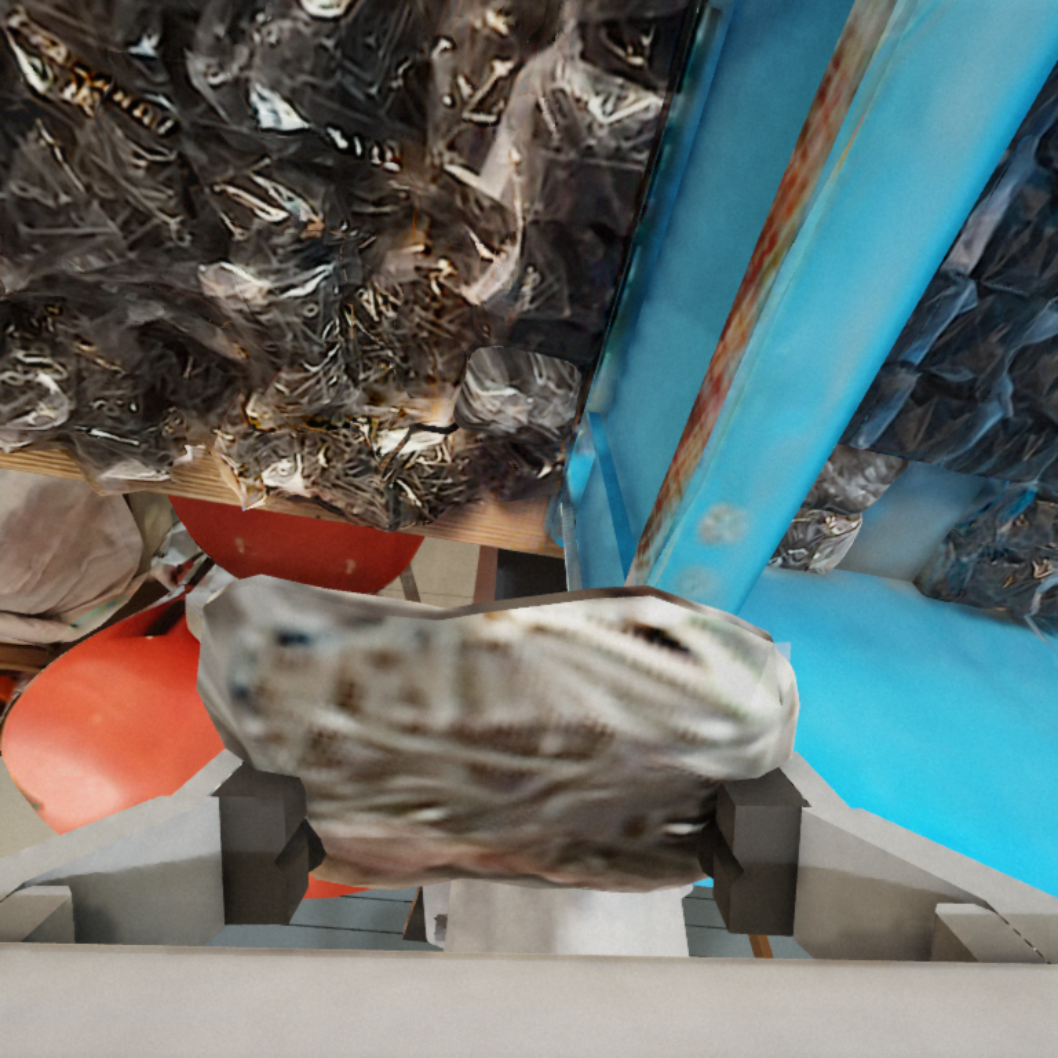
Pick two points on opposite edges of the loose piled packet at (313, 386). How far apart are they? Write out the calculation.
Real size ≈ 7.1 cm
Endpoints: (239, 377), (358, 392)
Size in the image = √((358 − 239)² + (392 − 377)²) = 120 px
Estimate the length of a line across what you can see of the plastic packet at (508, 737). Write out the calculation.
Real size ≈ 7.7 cm
Endpoints: (216, 729), (793, 745)
Size in the image = √((793 − 216)² + (745 − 729)²) = 577 px
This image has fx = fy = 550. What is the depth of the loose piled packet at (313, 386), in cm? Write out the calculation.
Depth = focal length × real size / size in the image = 550 × 7.1 / 120 = 32.5 cm
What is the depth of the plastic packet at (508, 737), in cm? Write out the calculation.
Depth = focal length × real size / size in the image = 550 × 7.7 / 577 = 7.3 cm
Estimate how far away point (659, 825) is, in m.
0.08
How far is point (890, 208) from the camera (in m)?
0.10
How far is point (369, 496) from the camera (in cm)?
38.5
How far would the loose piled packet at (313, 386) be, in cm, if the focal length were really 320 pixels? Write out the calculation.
Depth = focal length × real size / size in the image = 320 × 7.1 / 120 = 18.9 cm
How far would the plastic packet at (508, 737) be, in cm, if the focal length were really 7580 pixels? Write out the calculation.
Depth = focal length × real size / size in the image = 7580 × 7.7 / 577 = 101.2 cm
